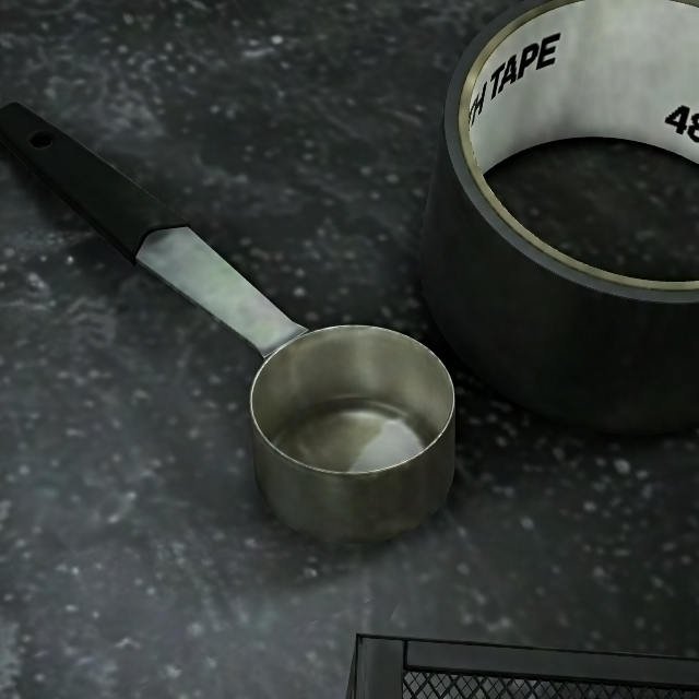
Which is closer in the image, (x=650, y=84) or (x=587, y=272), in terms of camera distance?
(x=587, y=272)

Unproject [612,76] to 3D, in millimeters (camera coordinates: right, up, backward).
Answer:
(60, 62, -603)

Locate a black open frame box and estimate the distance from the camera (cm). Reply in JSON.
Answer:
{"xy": [435, 655], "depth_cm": 41.4}

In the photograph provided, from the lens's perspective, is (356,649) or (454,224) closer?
(356,649)

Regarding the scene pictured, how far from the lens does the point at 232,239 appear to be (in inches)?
23.46

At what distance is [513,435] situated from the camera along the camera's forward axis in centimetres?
57.2

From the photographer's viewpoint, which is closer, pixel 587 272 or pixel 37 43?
pixel 587 272

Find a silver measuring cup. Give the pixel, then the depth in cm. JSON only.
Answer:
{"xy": [321, 404], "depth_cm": 56.9}

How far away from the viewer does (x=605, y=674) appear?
0.41 meters

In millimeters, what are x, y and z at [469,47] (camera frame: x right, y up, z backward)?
(26, 65, -568)

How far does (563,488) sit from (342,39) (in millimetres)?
132

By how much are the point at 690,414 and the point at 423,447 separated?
0.06 metres

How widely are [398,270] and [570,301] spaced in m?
0.07

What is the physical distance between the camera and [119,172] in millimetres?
590

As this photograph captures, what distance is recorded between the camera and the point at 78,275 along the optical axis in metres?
0.59

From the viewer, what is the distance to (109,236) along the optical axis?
57.6cm

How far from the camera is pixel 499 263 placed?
54.6 centimetres

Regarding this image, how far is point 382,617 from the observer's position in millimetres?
544

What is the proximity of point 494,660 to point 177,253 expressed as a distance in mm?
182
